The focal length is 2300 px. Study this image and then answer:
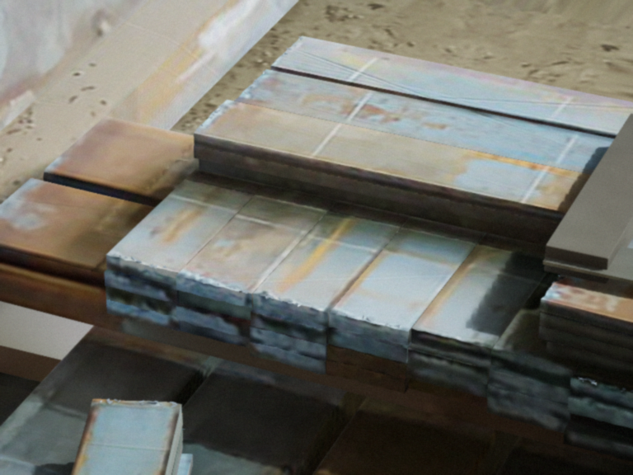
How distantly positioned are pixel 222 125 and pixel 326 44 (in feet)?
0.362

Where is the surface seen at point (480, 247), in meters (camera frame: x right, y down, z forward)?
(0.081, 0.005, 1.138)

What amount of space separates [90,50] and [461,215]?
0.378m

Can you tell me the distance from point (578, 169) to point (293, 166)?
0.476ft

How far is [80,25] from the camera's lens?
142.2 centimetres

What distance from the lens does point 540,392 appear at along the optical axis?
105.4cm

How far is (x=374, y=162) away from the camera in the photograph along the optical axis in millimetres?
1166

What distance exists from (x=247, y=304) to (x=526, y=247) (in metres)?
0.143

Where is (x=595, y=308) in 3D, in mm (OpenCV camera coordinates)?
(126, 32, 1040)

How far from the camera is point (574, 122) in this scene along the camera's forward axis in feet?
3.948

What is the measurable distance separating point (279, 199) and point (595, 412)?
0.224m

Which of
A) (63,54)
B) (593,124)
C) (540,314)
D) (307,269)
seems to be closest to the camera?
(540,314)

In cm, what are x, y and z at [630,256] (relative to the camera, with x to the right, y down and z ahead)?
(14.5, 0.9, 106.3)

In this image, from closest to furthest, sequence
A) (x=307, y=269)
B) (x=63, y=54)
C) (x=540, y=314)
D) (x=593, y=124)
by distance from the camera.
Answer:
(x=540, y=314) → (x=307, y=269) → (x=593, y=124) → (x=63, y=54)

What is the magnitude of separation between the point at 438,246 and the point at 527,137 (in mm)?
90

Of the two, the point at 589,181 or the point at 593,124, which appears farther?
the point at 593,124

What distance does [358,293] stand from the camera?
110.1 cm

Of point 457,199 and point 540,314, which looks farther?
point 457,199

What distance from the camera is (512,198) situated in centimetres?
113.5

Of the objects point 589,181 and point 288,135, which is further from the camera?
point 288,135

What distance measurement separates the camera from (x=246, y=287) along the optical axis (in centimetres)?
110.6

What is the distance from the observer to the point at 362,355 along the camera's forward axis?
108.8cm

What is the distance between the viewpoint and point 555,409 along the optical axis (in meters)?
1.054
